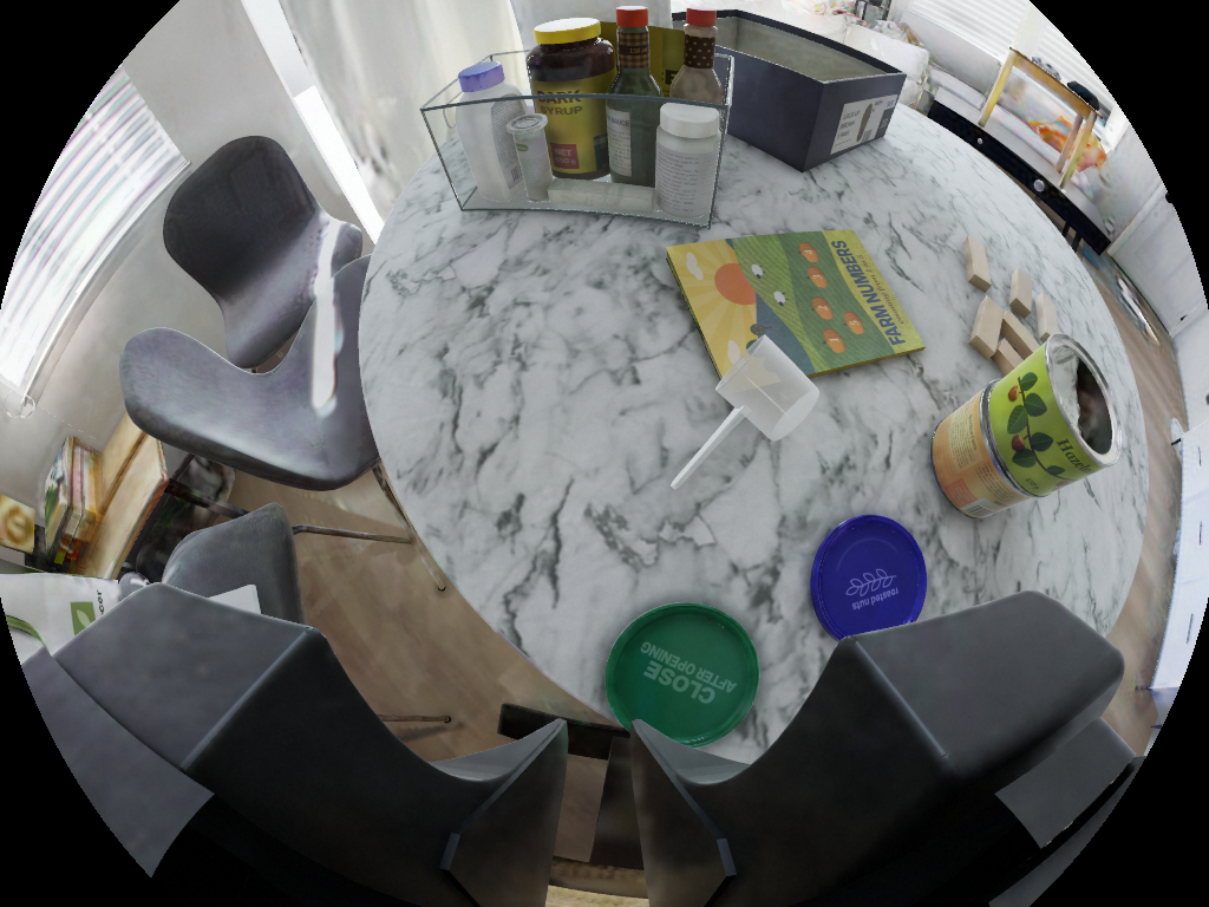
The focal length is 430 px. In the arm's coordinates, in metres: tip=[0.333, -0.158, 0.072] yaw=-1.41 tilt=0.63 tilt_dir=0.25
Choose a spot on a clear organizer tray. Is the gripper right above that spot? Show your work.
Clear organizer tray: at (575, 165)
Spot straight below the gripper: (614, 674)
Gap right in the picture ~ -0.026 m
Gap up in the picture ~ 0.365 m
Picture right, in the arm's axes = (cos(yaw), sin(yaw)) = (cos(-1.41), sin(-1.41)) = (0.160, -0.987)
Picture up, in the arm's axes = (-sin(yaw), cos(yaw)) = (0.987, 0.160)
Move = gap right * picture right + gap up * picture up = -0.026 * (0.160, -0.987) + 0.365 * (0.987, 0.160) = (0.356, 0.084) m
Target = tip + move = (0.333, -0.158) + (0.356, 0.084) = (0.689, -0.074) m
Length of the move = sqrt(0.356**2 + 0.084**2) = 0.366 m
Lined up (within 0.02 m)? 0.366 >= 0.02, so no
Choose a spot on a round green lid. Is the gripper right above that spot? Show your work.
Round green lid: at (668, 650)
Spot straight below the gripper: (614, 674)
Gap right in the picture ~ 0.031 m
Gap up in the picture ~ 0.013 m
Picture right, in the arm's axes = (cos(yaw), sin(yaw)) = (cos(-1.41), sin(-1.41)) = (0.160, -0.987)
Picture up, in the arm's axes = (-sin(yaw), cos(yaw)) = (0.987, 0.160)
Move = gap right * picture right + gap up * picture up = 0.031 * (0.160, -0.987) + 0.013 * (0.987, 0.160) = (0.018, -0.029) m
Target = tip + move = (0.333, -0.158) + (0.018, -0.029) = (0.351, -0.187) m
Length of the move = sqrt(0.018**2 + (-0.029)**2) = 0.034 m
Lined up (within 0.02 m)? 0.034 >= 0.02, so no
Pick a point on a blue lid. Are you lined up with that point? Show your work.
Blue lid: at (880, 556)
Spot straight below the gripper: (614, 674)
Gap right in the picture ~ 0.169 m
Gap up in the picture ~ 0.057 m
Picture right, in the arm's axes = (cos(yaw), sin(yaw)) = (cos(-1.41), sin(-1.41)) = (0.160, -0.987)
Picture up, in the arm's axes = (-sin(yaw), cos(yaw)) = (0.987, 0.160)
Move = gap right * picture right + gap up * picture up = 0.169 * (0.160, -0.987) + 0.057 * (0.987, 0.160) = (0.083, -0.158) m
Target = tip + move = (0.333, -0.158) + (0.083, -0.158) = (0.416, -0.316) m
Length of the move = sqrt(0.083**2 + (-0.158)**2) = 0.178 m
Lined up (within 0.02 m)? 0.178 >= 0.02, so no
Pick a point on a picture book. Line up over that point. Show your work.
Picture book: at (853, 306)
Spot straight below the gripper: (614, 674)
Gap right in the picture ~ 0.195 m
Gap up in the picture ~ 0.250 m
Picture right, in the arm's axes = (cos(yaw), sin(yaw)) = (cos(-1.41), sin(-1.41)) = (0.160, -0.987)
Picture up, in the arm's axes = (-sin(yaw), cos(yaw)) = (0.987, 0.160)
Move = gap right * picture right + gap up * picture up = 0.195 * (0.160, -0.987) + 0.250 * (0.987, 0.160) = (0.278, -0.152) m
Target = tip + move = (0.333, -0.158) + (0.278, -0.152) = (0.611, -0.310) m
Length of the move = sqrt(0.278**2 + (-0.152)**2) = 0.317 m
Lined up before the move (within 0.02 m)? 0.317 >= 0.02, so no
